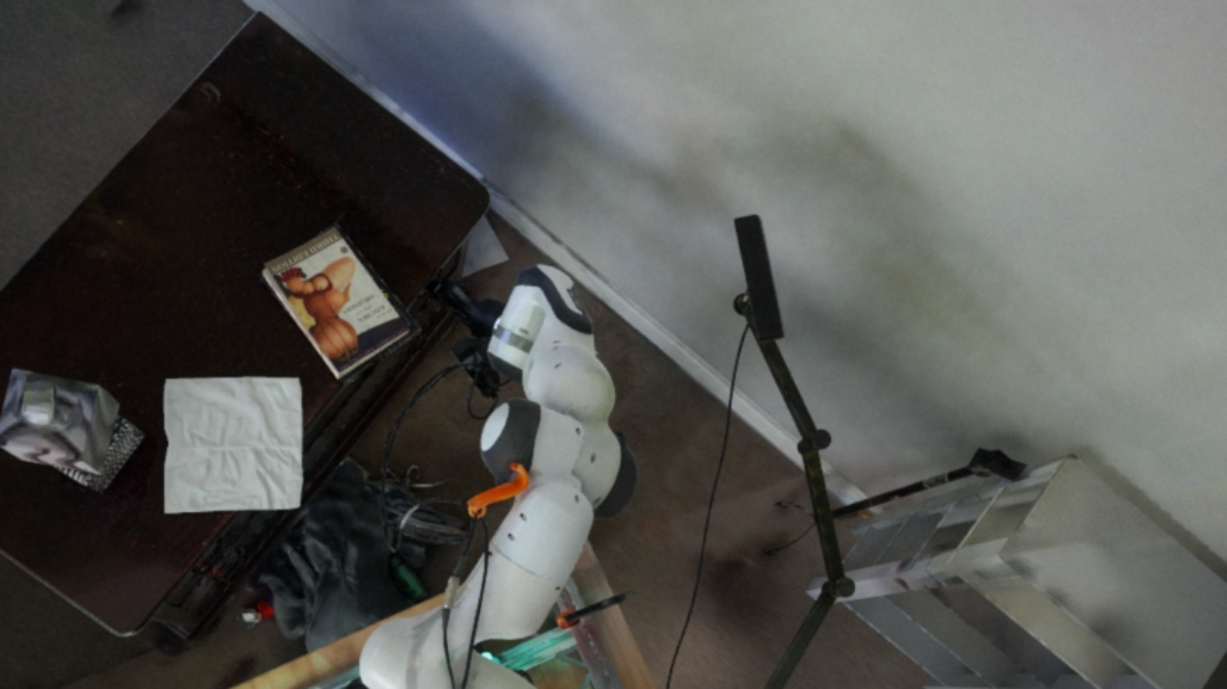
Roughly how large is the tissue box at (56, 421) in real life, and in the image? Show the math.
True span ≈ 15.6 cm
Endpoints: (2, 411), (112, 432)
Span in the image = √((112 - 2)² + (432 - 411)²) = 112 px
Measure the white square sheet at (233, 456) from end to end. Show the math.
True span ≈ 20.8 cm
Endpoints: (233, 377), (233, 510)
Span in the image = 510 - 377 = 133 px
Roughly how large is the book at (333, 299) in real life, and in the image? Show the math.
True span ≈ 20.4 cm
Endpoints: (296, 248), (374, 354)
Span in the image = √((374 - 296)² + (354 - 248)²) = 132 px
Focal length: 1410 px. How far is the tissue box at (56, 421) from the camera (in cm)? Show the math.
Distance = focal length × true span / span in the image = 1410 × 15.6 / 112 = 196.4 cm
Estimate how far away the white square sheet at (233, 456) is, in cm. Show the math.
Distance = focal length × true span / span in the image = 1410 × 20.8 / 133 = 220.5 cm
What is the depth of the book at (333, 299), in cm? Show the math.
Distance = focal length × true span / span in the image = 1410 × 20.4 / 132 = 217.9 cm
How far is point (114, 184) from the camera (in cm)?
220.9
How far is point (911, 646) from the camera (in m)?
3.06
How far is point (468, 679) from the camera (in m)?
1.77
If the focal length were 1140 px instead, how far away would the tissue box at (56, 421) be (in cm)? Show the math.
Distance = focal length × true span / span in the image = 1140 × 15.6 / 112 = 158.8 cm
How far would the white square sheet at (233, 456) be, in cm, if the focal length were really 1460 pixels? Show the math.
Distance = focal length × true span / span in the image = 1460 × 20.8 / 133 = 228.3 cm
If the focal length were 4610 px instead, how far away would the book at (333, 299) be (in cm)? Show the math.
Distance = focal length × true span / span in the image = 4610 × 20.4 / 132 = 712.5 cm
